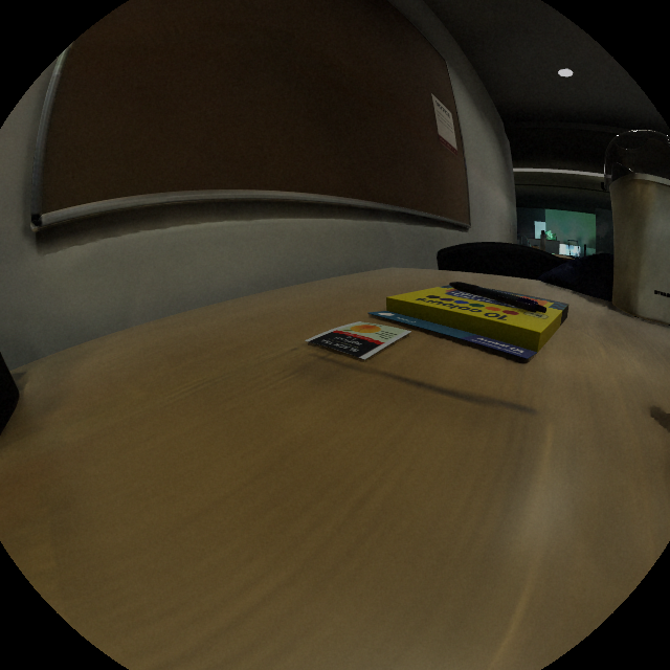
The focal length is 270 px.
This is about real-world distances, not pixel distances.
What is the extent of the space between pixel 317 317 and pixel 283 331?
0.048 meters

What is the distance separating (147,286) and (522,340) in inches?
18.63

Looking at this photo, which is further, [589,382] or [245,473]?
[589,382]

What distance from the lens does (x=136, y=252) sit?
324mm

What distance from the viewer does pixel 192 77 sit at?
0.275 metres

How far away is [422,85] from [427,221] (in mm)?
695

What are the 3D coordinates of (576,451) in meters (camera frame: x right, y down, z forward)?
(0.093, 0.045, 0.068)

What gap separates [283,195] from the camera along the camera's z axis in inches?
18.73

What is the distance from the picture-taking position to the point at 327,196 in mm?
560

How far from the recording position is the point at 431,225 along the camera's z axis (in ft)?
3.312

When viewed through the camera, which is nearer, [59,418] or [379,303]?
[59,418]

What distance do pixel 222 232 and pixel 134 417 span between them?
396mm

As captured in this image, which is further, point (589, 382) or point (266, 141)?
point (266, 141)

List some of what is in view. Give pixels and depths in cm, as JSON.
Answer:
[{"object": "dark blue cloth", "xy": [578, 277], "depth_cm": 35.0}, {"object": "dark pen", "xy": [515, 299], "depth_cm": 20.7}, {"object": "tea packet", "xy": [372, 341], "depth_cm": 19.0}]

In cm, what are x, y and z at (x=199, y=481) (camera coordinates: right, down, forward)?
(-4.8, 5.1, 7.7)

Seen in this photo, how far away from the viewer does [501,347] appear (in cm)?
16.1

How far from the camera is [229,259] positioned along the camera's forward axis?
44.8 centimetres

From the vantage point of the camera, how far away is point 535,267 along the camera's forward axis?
0.736 metres
